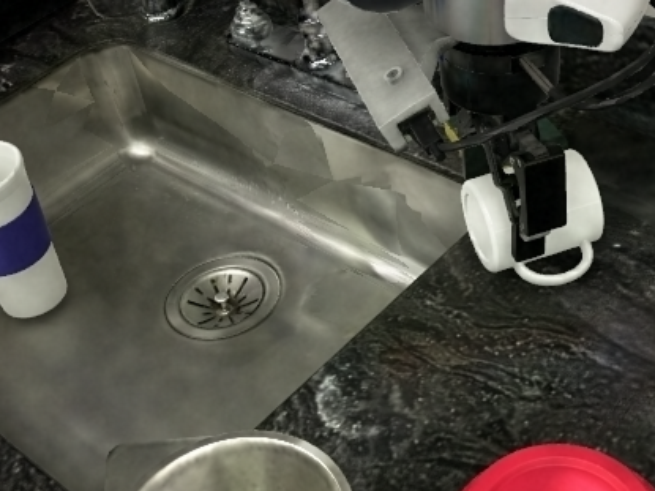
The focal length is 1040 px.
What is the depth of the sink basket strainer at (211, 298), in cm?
105.3
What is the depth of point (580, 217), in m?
0.728
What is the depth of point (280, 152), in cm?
100.8
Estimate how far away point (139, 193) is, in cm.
114.2
